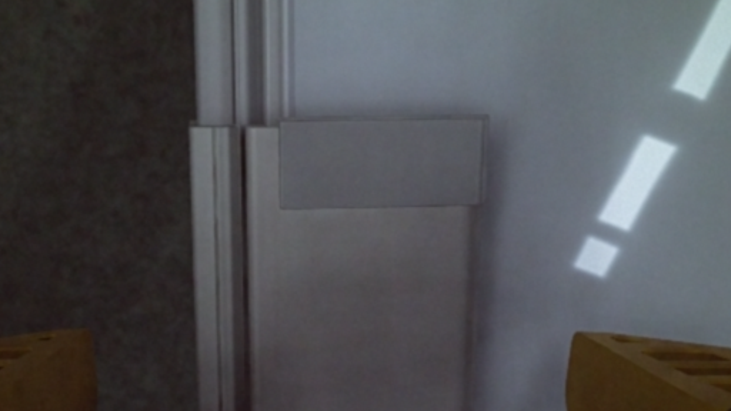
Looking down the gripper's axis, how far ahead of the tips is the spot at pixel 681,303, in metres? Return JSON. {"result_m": 0.018}
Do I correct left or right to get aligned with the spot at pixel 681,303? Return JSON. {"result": "right"}
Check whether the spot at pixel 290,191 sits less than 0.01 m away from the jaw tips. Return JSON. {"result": false}
